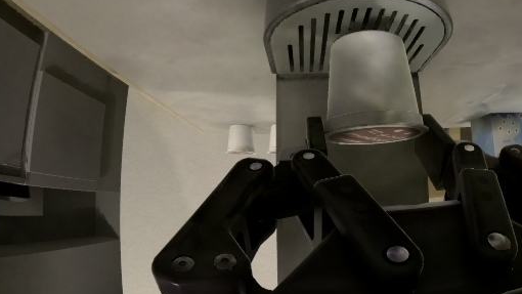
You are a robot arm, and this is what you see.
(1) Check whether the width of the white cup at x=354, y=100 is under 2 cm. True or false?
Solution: False
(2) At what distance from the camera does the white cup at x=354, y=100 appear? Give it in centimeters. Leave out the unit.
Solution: 13.8
